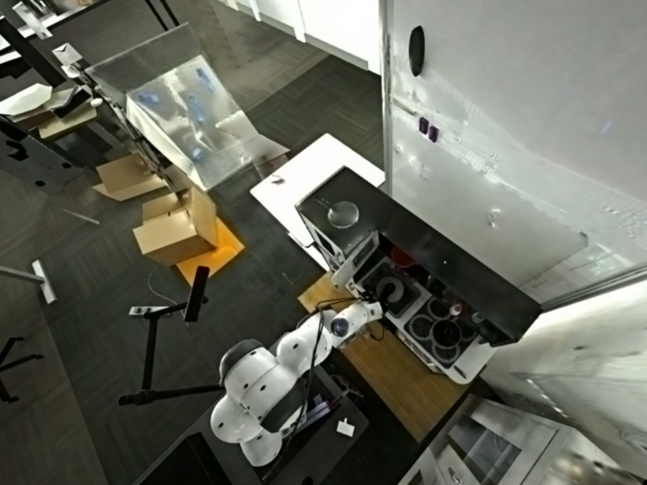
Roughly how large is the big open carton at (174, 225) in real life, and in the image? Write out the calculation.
True size: about 68.4 cm
Edge pixels: (164, 195), (187, 259)
Size in pixels = sqrt((187 - 164)^2 + (259 - 195)^2) = 68 px
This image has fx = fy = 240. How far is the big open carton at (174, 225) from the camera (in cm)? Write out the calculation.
Distance = focal length * true size / size in pixels = 240 * 68.4 / 68 = 241.4 cm
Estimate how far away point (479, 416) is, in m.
1.316
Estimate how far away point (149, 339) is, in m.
0.795
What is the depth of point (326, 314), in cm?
89.3
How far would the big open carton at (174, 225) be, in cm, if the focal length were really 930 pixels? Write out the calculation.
Distance = focal length * true size / size in pixels = 930 * 68.4 / 68 = 935.5 cm
